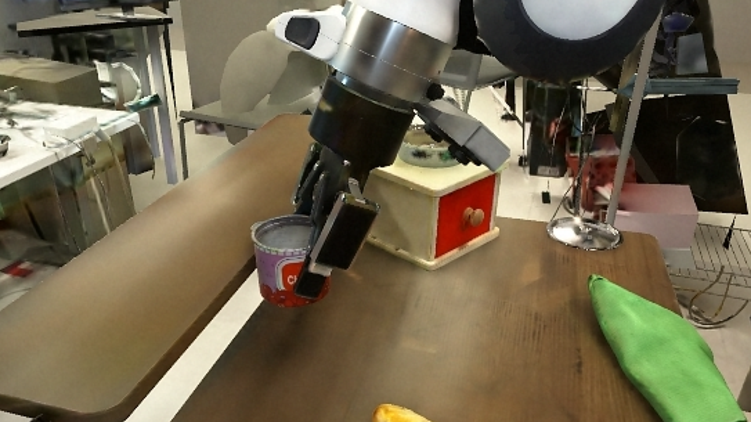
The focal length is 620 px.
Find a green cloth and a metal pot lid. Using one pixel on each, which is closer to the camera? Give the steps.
Green cloth: pixel (683, 386), depth ≈ 53.7 cm
Metal pot lid: pixel (587, 234), depth ≈ 83.2 cm
Comparison: 53.7 < 83.2
Closer to the camera: green cloth
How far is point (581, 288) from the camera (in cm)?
71.8
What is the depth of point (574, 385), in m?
0.569
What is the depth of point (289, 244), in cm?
51.7
